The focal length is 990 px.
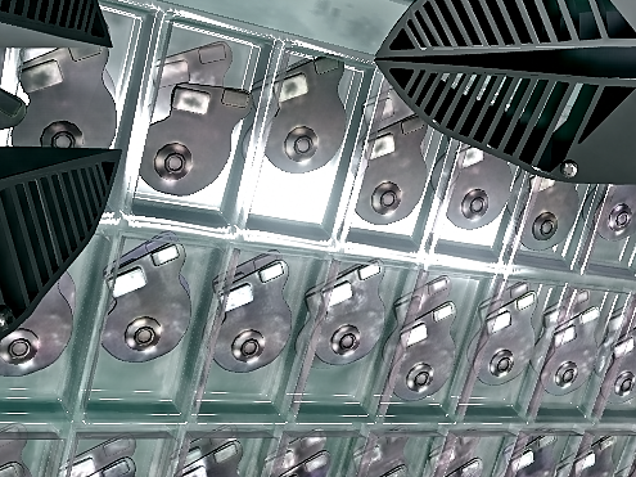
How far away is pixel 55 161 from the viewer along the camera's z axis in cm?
16.4

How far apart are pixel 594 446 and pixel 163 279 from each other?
0.160 m

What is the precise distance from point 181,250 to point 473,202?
0.253 ft

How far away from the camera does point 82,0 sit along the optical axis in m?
0.170

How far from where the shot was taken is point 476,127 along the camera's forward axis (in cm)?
20.5

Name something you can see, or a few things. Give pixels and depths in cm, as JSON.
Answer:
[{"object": "small rounded plate", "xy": [198, 126], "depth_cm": 21.7}]

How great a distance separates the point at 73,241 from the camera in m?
0.169

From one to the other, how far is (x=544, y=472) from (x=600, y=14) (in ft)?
0.542

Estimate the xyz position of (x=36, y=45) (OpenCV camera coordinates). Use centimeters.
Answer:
(-5.0, -3.4, 18.0)

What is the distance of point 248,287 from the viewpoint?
0.772 ft

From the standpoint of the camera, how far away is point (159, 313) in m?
0.229

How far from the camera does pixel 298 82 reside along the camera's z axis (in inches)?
8.74

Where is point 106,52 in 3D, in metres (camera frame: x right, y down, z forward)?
(-0.042, -0.038, 0.203)

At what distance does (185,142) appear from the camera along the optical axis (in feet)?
0.711
